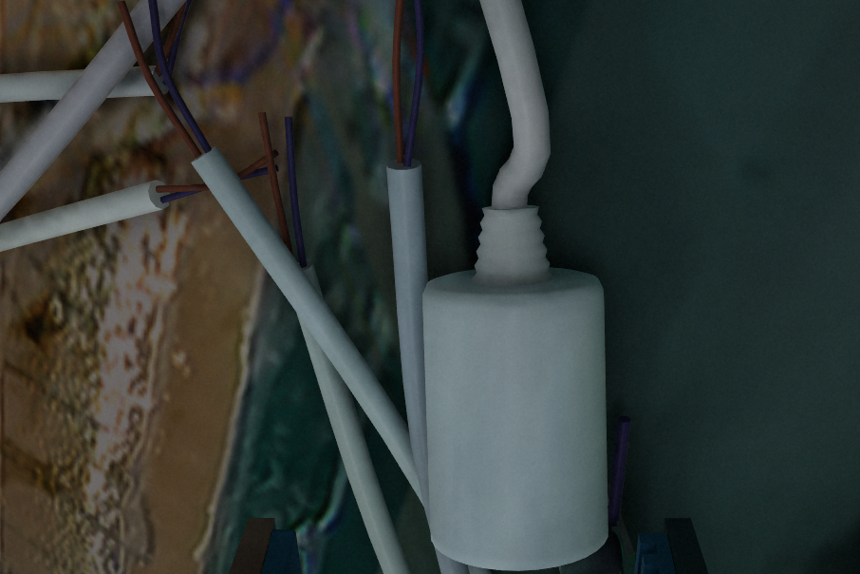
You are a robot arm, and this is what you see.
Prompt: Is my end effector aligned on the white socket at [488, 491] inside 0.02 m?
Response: yes

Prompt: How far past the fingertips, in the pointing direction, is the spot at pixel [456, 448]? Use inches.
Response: Roughly 0.5 in.

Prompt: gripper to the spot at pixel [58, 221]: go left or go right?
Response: Left.

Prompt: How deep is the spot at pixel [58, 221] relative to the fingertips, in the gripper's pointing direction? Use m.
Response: Close to 0.063 m.

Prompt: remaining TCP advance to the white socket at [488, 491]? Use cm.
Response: I'd say 0.8 cm.

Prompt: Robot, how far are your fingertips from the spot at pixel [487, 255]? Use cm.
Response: Distance is 4.4 cm.

